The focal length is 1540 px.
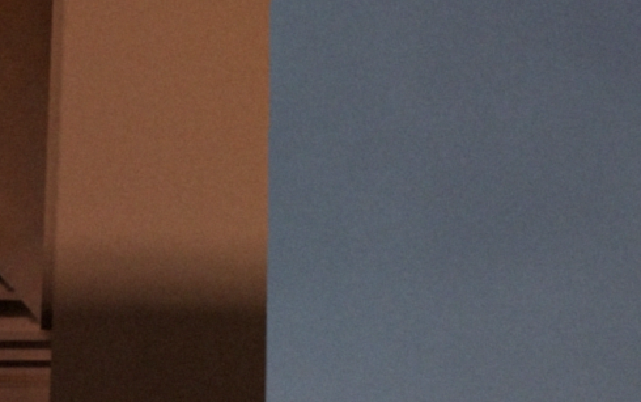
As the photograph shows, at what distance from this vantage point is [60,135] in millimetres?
94

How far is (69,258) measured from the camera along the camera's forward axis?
93 mm

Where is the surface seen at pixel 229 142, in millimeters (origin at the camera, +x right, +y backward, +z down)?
(-6, -95, -4)

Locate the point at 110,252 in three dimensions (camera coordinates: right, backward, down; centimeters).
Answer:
(-1.3, -9.3, 0.3)

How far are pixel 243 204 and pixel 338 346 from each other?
306 mm

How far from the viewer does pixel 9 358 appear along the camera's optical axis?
31.4cm

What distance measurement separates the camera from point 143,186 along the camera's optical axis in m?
0.09

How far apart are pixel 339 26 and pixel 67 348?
0.33m

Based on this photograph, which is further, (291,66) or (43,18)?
(291,66)

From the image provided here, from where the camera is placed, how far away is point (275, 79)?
41.3cm

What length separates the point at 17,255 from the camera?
0.664 feet

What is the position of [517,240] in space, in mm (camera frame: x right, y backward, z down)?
(52, -410, 10)

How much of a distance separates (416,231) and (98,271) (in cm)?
31.7

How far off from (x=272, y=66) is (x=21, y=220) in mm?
236

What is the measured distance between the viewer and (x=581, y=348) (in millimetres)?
404

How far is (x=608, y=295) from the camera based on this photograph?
409 millimetres

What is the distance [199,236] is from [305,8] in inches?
12.99

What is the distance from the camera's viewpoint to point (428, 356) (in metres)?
0.40

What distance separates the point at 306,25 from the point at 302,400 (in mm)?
101
